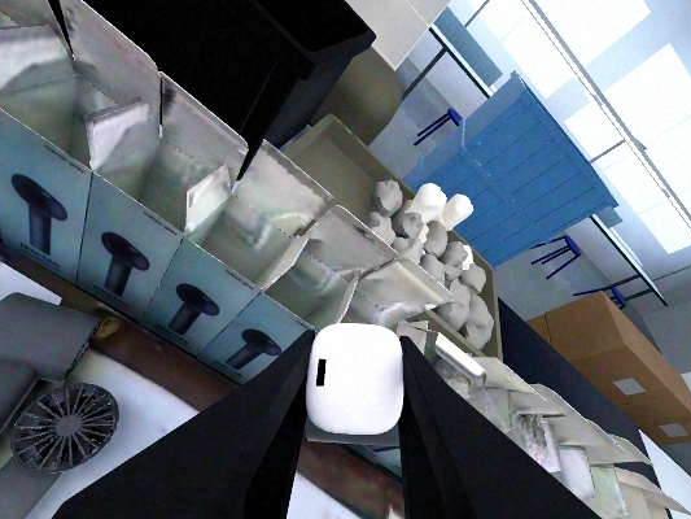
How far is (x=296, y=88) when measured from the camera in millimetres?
419

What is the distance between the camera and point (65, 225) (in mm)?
277

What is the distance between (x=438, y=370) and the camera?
347 millimetres

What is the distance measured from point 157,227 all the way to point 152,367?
0.169 metres

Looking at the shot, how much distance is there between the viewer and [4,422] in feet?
0.782

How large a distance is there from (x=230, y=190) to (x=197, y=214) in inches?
1.80

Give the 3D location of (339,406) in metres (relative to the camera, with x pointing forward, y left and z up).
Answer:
(0.094, 0.002, -0.043)

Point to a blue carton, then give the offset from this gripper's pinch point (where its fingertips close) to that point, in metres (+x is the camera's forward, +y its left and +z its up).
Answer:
[219, 286], offset (0.156, 0.108, 0.009)

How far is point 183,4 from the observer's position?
0.379m

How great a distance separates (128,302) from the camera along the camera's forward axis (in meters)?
0.337

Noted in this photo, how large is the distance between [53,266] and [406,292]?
344 millimetres

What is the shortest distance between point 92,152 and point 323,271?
0.195m

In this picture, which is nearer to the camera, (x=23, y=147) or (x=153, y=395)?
(x=23, y=147)

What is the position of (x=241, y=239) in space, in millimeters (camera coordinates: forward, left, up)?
(326, 103, 20)

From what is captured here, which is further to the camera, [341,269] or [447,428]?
[341,269]

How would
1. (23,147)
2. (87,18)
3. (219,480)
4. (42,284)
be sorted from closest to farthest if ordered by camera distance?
(219,480) → (87,18) → (23,147) → (42,284)

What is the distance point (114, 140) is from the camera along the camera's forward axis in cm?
23.3

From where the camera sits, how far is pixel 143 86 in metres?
0.235
